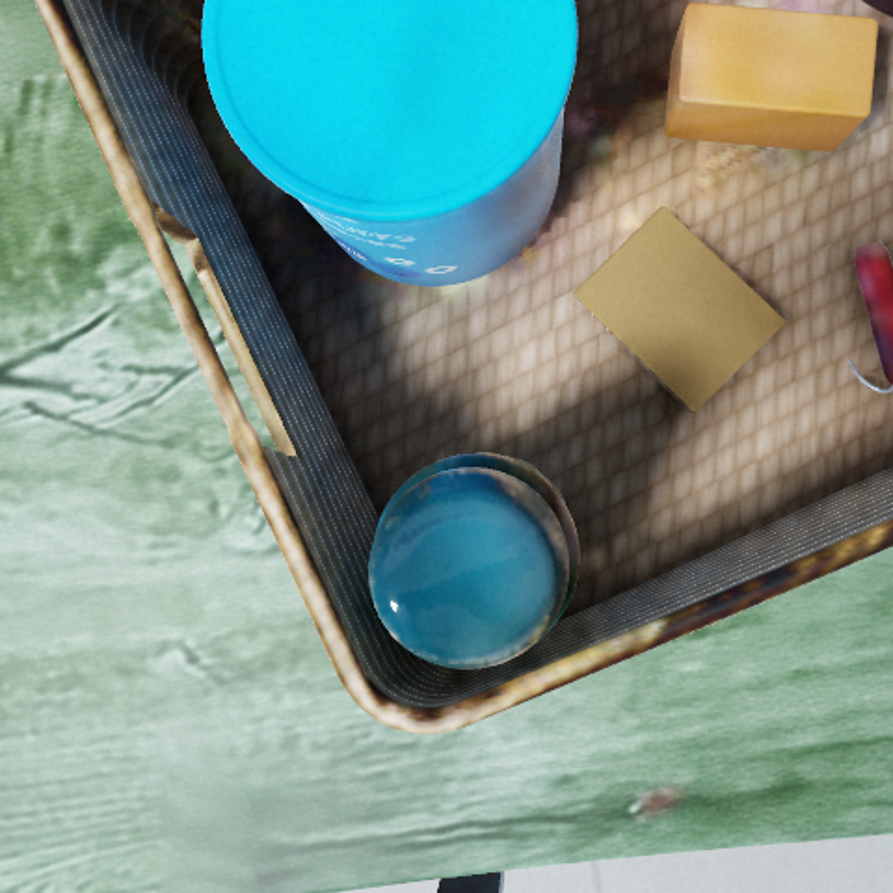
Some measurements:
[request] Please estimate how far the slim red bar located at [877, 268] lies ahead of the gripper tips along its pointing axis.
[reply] Approx. 29.7 cm.
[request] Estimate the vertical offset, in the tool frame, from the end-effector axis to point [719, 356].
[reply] 6.4 cm down.
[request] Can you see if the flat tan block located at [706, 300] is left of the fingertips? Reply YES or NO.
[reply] NO.
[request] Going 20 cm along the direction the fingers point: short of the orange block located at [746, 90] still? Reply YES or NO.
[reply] YES.
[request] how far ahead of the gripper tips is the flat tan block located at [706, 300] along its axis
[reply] Approx. 29.4 cm.
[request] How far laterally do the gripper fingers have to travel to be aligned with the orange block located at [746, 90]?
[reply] 7.8 cm right.
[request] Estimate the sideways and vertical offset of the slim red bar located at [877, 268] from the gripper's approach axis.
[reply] 13.3 cm right, 3.5 cm down.
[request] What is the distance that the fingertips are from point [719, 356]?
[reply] Approx. 29.9 cm.
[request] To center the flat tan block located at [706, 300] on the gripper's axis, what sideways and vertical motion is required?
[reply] 7.0 cm right, 4.6 cm down.
